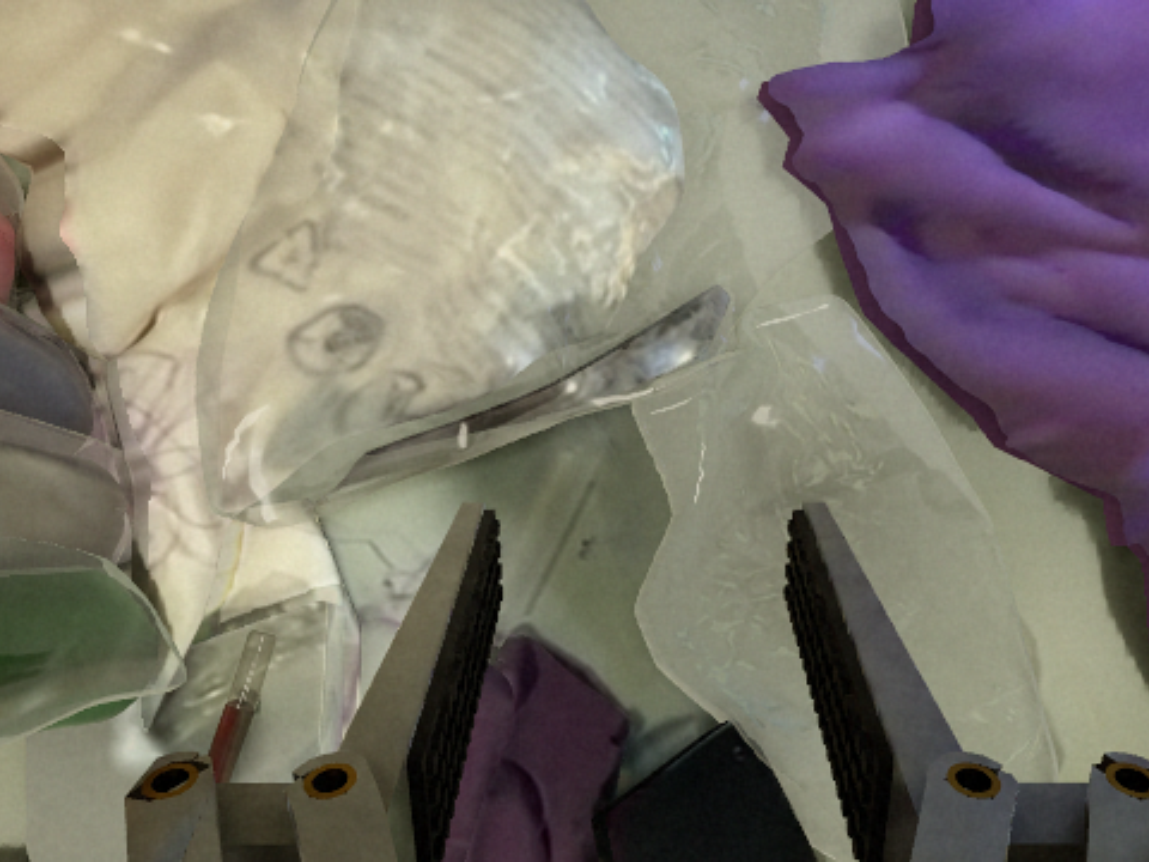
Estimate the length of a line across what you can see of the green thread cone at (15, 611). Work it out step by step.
Real size ≈ 5.2 cm
Opposite edges: (8, 541), (28, 734)
Size in pixels = √((28 − 8)² + (734 − 541)²) = 194 px
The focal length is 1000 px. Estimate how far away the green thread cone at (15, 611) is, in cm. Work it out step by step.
Distance from the camera = focal length × real size / size in pixels = 1000 × 5.2 / 194 = 26.8 cm
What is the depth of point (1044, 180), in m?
0.268
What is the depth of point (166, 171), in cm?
30.3
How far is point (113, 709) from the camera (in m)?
0.298
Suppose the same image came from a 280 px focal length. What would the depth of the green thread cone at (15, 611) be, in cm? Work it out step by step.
Distance from the camera = focal length × real size / size in pixels = 280 × 5.2 / 194 = 7.5 cm
